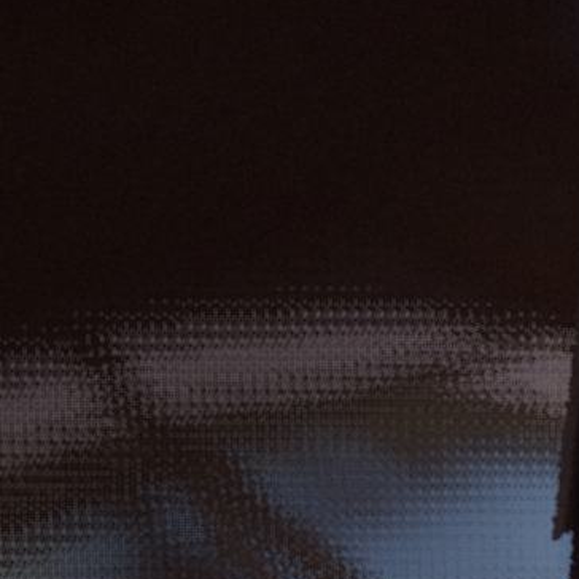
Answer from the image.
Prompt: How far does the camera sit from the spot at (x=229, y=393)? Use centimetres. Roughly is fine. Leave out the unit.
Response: 13

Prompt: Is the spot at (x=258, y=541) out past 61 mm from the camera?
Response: yes

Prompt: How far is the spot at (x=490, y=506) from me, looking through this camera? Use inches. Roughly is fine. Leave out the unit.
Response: 7

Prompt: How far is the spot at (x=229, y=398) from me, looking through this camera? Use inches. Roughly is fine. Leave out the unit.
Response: 5

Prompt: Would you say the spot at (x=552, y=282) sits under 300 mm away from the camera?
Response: yes

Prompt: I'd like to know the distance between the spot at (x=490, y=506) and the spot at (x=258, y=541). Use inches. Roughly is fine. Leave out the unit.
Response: 2

